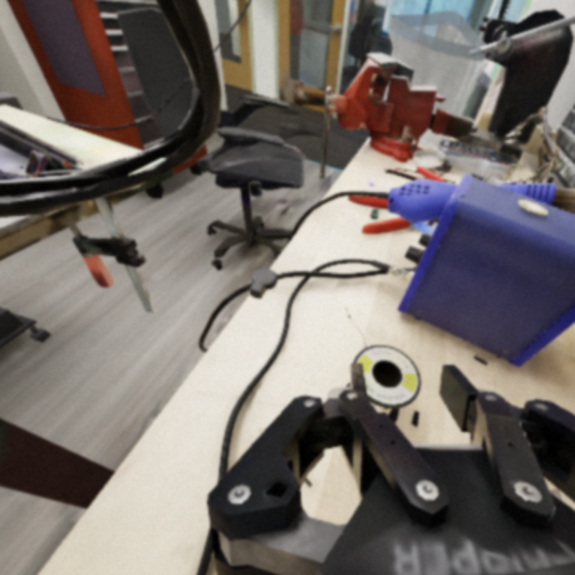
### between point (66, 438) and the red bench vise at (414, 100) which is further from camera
point (66, 438)

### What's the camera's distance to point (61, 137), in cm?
65.8 centimeters

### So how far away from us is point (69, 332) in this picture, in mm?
1467 millimeters

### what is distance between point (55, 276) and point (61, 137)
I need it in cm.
133.6 centimeters

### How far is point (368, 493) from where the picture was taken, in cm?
6.6 centimeters

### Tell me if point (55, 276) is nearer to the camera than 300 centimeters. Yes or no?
yes

